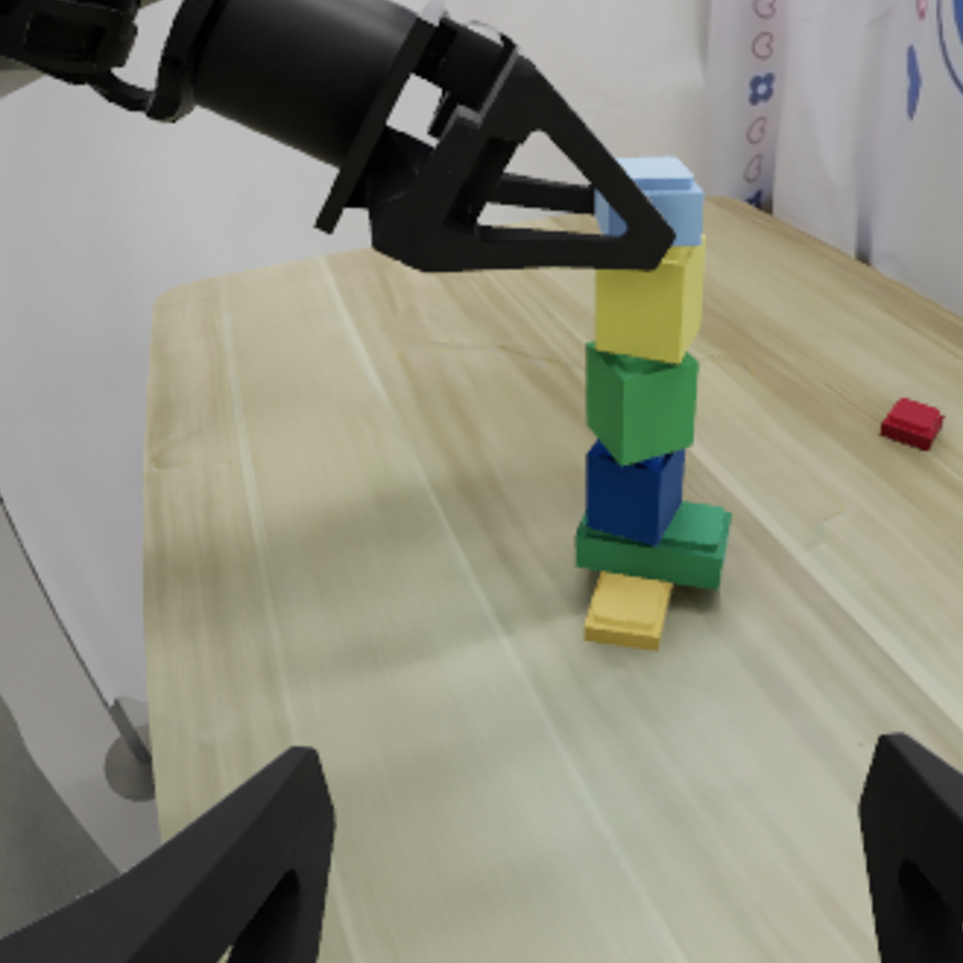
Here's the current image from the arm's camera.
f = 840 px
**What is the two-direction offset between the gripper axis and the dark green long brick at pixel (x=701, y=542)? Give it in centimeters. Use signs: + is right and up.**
+4.6, -10.7

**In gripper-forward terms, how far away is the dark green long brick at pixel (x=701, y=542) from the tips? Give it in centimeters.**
22.8

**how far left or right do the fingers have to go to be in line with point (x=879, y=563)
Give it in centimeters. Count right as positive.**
+14.0

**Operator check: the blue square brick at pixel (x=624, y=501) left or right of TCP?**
right

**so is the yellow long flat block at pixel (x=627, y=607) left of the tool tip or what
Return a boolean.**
false

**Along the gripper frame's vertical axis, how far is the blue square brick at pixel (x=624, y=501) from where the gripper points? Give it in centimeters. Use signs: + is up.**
-8.7

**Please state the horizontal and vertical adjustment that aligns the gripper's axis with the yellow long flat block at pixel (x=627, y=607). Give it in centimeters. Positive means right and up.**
+1.6, -13.2

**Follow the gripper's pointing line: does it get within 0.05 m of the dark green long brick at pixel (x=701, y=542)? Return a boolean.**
false

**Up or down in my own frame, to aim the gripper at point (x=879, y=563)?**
down

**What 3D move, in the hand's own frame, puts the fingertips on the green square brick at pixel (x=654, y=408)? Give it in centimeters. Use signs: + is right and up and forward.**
+2.4, -4.2, +21.8

